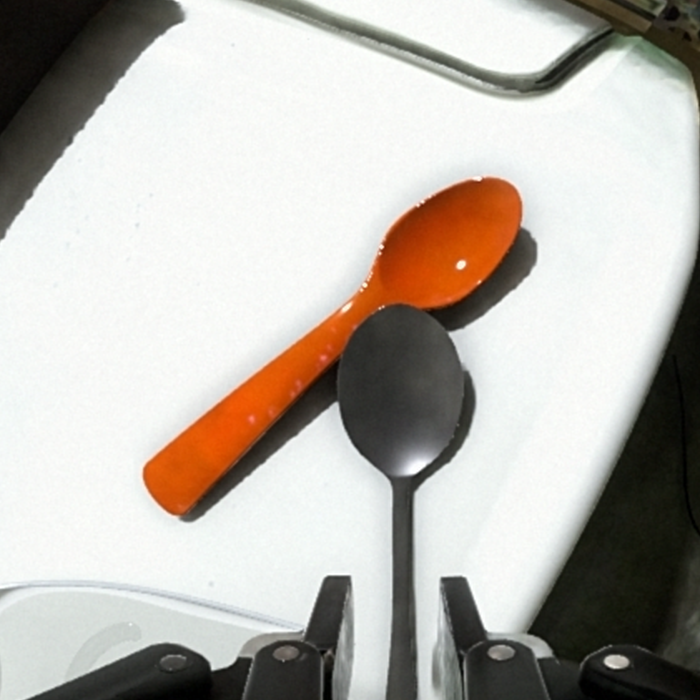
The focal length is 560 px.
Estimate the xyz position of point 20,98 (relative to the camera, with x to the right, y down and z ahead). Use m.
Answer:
(-0.140, -0.109, 0.195)

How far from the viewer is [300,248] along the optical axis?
0.19 m

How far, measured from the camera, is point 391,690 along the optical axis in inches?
7.01

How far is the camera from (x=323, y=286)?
0.19 meters

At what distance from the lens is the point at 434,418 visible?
0.18 meters

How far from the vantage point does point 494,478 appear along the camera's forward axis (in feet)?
0.59

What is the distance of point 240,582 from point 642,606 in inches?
48.23

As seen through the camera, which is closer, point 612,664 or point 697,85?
point 612,664

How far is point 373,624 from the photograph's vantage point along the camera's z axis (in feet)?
0.60

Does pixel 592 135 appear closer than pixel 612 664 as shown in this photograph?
No

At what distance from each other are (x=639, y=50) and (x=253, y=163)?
0.21 metres

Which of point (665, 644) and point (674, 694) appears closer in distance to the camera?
point (674, 694)

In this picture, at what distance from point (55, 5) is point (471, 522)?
25.1cm

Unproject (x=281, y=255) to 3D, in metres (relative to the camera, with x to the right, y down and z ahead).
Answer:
(-0.023, -0.032, 0.188)

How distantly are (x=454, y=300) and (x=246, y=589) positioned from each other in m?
0.12

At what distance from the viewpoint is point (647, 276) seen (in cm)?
17.5

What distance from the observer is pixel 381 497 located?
183 millimetres
